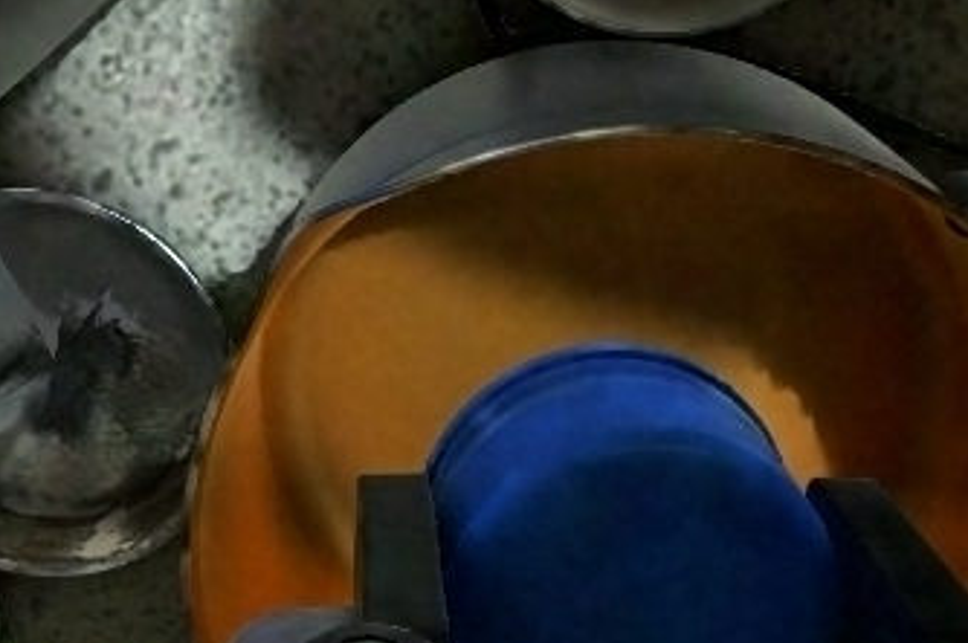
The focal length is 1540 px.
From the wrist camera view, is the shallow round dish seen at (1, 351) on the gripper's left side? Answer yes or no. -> yes
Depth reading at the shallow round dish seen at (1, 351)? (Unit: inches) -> approx. 20.0 in
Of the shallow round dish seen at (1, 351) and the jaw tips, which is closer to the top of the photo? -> the shallow round dish seen at (1, 351)
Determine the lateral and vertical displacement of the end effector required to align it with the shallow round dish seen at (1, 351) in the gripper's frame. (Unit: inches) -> left: 5.4 in and down: 3.5 in
